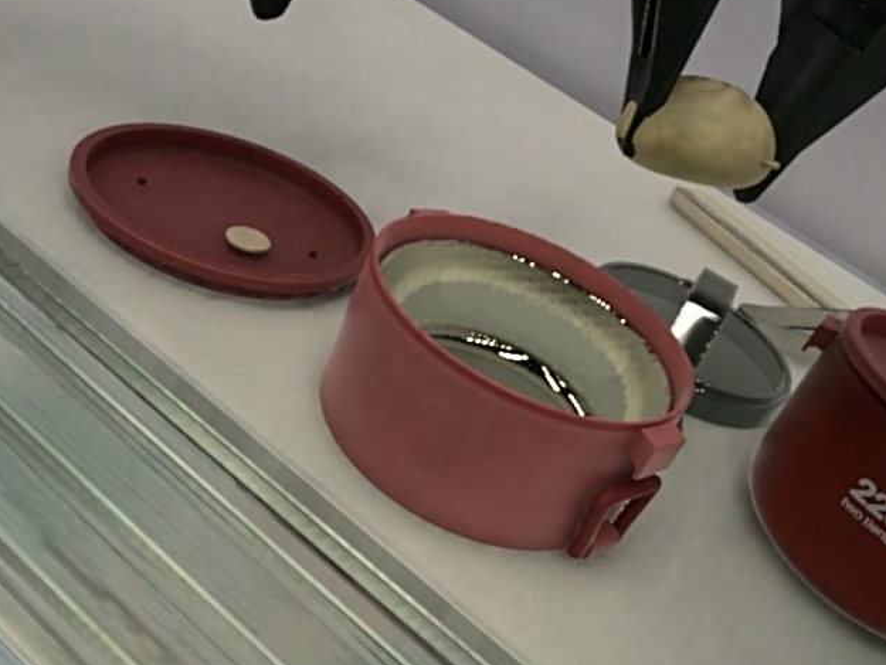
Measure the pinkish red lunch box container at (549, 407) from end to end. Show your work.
Physical size ≈ 13.7 cm
Opposite edges: (341, 320), (673, 459)
Apparent size = √((673 - 341)² + (459 - 320)²) = 360 px
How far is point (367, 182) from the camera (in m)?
0.555
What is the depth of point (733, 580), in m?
0.382
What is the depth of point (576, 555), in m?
0.340
